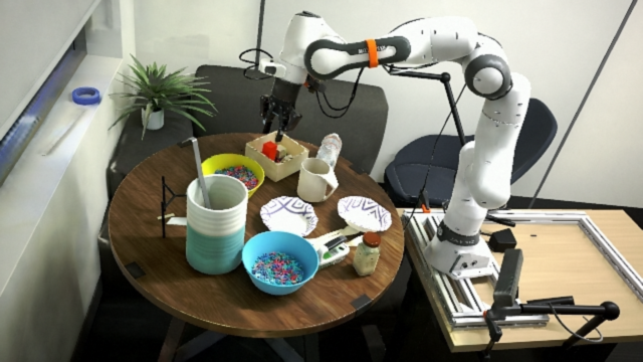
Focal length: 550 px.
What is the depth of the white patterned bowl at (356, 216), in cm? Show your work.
Actual size: about 15.0 cm
Edge pixels: (337, 208), (391, 221)
Size in the image = sqrt((391 - 337)^2 + (221 - 208)^2) = 56 px
Depth = focal length * actual size / size in the image = 550 * 15.0 / 56 = 147.3 cm
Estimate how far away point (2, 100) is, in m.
1.421
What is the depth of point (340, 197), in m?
1.575
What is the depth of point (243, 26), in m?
2.630
